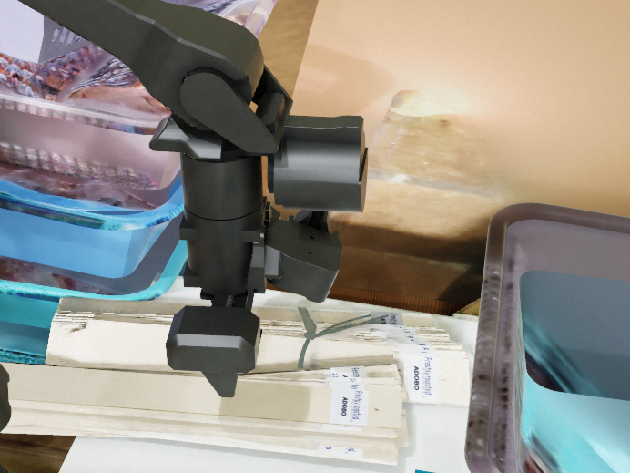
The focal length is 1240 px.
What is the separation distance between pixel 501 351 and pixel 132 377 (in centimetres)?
29.8

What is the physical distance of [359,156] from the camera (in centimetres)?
84.0

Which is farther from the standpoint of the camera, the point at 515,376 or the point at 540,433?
the point at 515,376

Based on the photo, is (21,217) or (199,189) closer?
(199,189)

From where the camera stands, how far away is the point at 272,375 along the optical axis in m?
1.043

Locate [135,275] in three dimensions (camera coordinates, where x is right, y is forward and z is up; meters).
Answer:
(-0.175, 1.208, -0.038)

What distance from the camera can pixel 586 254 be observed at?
1.130m

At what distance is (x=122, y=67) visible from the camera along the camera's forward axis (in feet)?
3.555

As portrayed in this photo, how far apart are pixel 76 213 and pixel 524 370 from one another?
45.1 centimetres

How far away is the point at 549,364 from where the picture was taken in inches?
36.60

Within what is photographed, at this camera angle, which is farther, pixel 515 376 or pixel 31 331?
pixel 31 331

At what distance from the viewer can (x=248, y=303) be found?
38.63 inches

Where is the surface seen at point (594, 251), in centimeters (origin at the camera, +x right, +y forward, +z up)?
(25.7, 113.8, -1.3)

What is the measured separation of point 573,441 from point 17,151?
0.569 m

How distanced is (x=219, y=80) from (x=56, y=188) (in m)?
0.356

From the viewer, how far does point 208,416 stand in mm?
972

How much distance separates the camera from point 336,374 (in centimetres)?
104.7
